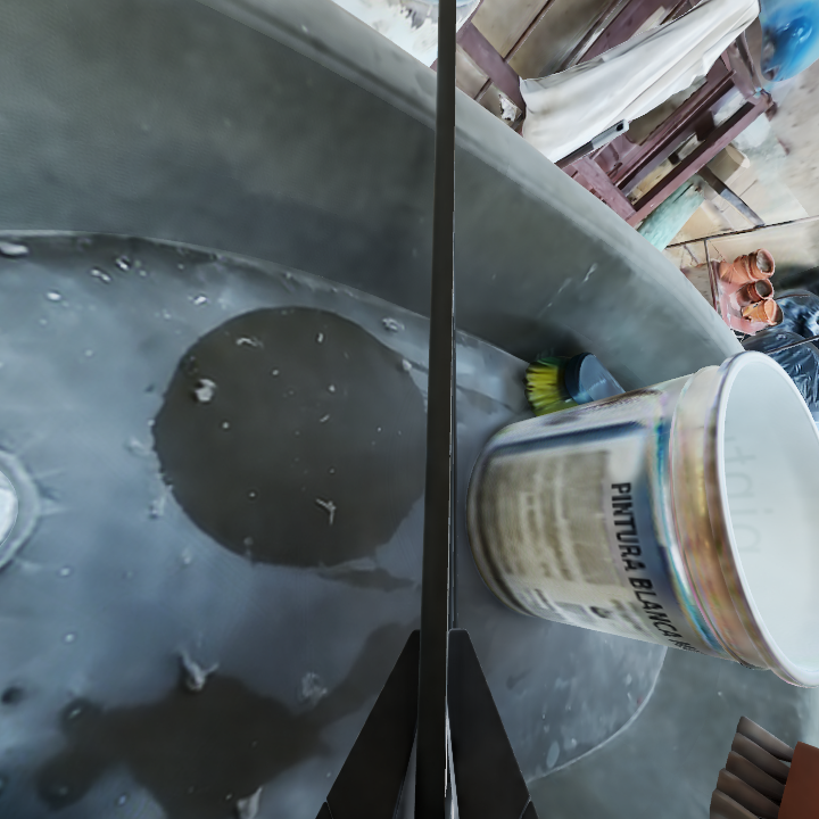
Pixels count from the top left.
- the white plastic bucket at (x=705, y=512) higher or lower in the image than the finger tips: higher
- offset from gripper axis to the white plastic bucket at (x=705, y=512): 11.6 cm right; 4.9 cm down
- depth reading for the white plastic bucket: 20.9 cm
